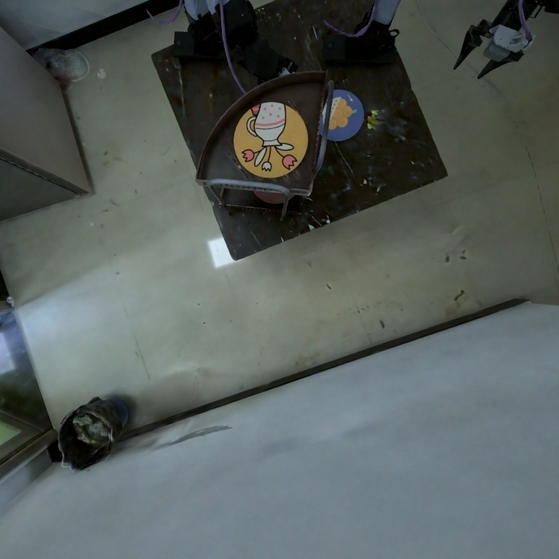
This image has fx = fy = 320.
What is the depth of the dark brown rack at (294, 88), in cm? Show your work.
Actual size ≈ 24.2 cm
Edge pixels: (210, 133), (325, 149)
Size in pixels = sqrt((325 - 210)^2 + (149 - 133)^2) = 116 px
Depth = focal length * actual size / size in pixels = 320 * 24.2 / 116 = 66.8 cm
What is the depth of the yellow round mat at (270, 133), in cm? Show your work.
Actual size ≈ 16.1 cm
Edge pixels: (270, 101), (270, 178)
Size in pixels = 178 - 101 = 77 px
Depth = focal length * actual size / size in pixels = 320 * 16.1 / 77 = 66.9 cm
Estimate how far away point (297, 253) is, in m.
1.70
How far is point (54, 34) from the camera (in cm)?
164.9
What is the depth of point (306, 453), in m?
0.98
